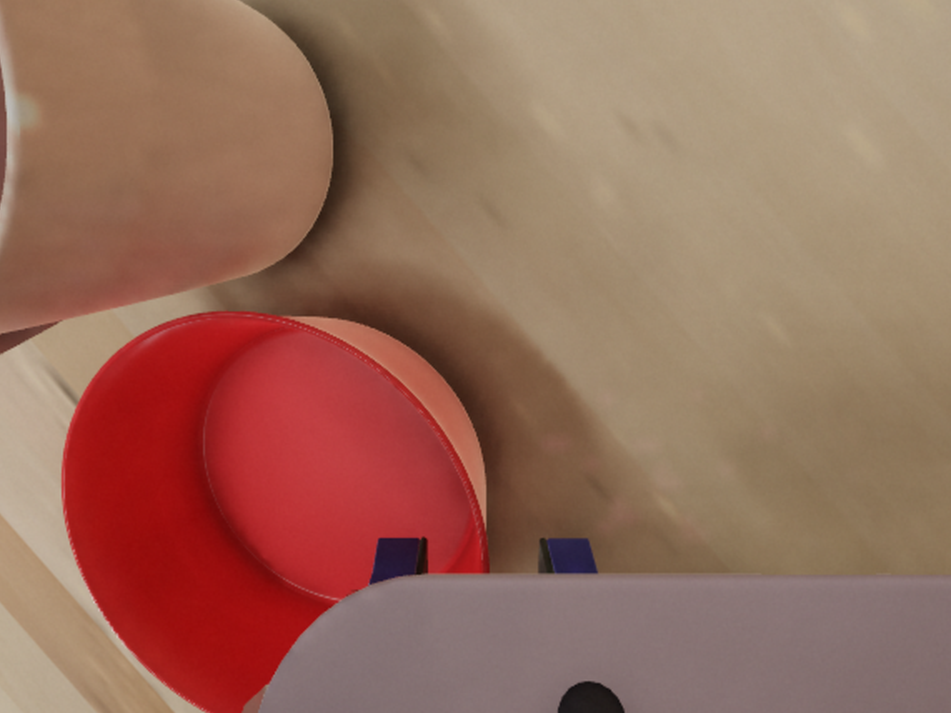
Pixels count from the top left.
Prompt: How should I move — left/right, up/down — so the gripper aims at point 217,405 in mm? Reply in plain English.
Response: Roughly 85mm left and 26mm up.

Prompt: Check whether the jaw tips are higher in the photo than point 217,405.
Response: Nope.

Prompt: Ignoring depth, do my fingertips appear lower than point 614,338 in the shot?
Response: Yep.

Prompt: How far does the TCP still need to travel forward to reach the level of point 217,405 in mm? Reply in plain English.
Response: Point 217,405: 52mm.

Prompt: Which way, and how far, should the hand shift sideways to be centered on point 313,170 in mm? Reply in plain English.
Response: That's 44mm left.

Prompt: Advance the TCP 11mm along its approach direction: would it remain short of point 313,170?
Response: yep

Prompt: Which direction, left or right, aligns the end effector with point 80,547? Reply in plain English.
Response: Pretty sure it's left.

